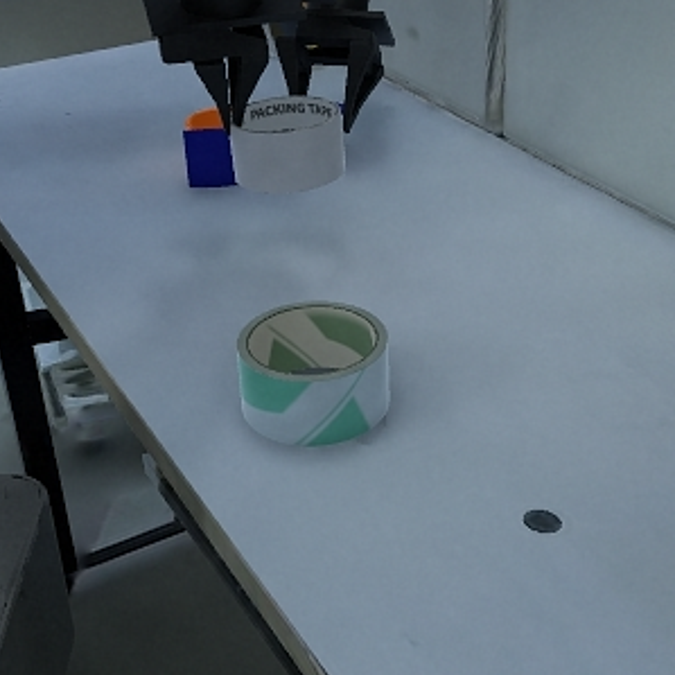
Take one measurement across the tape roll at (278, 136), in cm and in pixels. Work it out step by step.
Physical size ~ 8.0 cm
Edge pixels: (232, 149), (342, 139)
Apparent size = sqrt((342 - 232)**2 + (149 - 139)**2) = 110 px
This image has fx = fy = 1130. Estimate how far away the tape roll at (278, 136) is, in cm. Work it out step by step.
Distance = focal length * physical size / apparent size = 1130 * 8.0 / 110 = 82.2 cm
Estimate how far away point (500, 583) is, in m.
0.562
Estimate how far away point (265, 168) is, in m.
0.805
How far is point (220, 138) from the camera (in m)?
0.970
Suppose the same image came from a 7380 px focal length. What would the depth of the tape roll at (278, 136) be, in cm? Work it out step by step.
Distance = focal length * physical size / apparent size = 7380 * 8.0 / 110 = 536.7 cm
